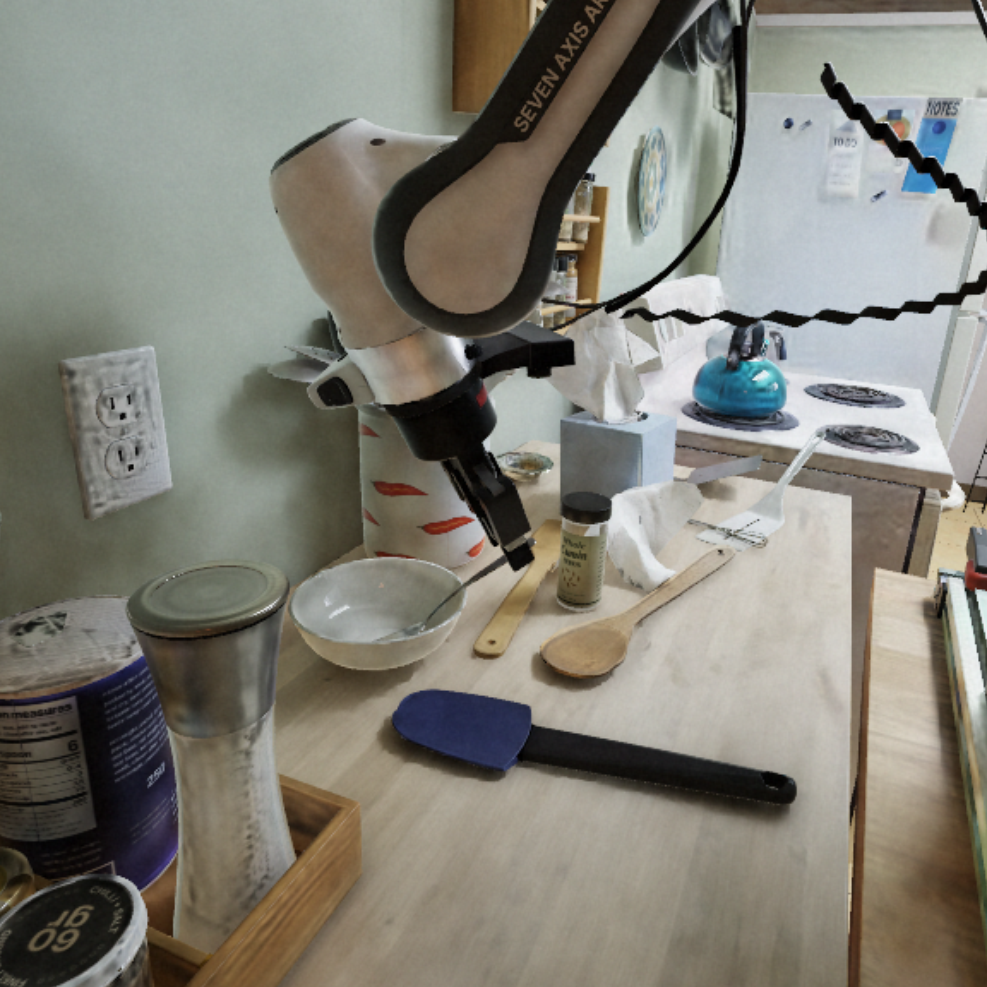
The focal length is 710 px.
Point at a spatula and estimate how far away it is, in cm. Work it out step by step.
Pixel: (461, 720)
Edges: (392, 713), (796, 794)
Apparent size = sqrt((796 - 392)**2 + (794 - 713)**2) = 412 px
Real size ~ 29.1 cm
Depth = focal length * real size / apparent size = 710 * 29.1 / 412 = 50.1 cm
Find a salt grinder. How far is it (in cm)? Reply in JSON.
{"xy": [211, 701], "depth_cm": 30.9}
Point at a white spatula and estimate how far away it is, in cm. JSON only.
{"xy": [763, 509], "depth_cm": 97.9}
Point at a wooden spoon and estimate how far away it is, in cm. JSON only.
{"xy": [597, 640], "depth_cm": 64.8}
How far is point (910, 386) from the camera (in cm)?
198.0
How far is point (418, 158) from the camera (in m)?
0.451
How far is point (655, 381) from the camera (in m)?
1.556
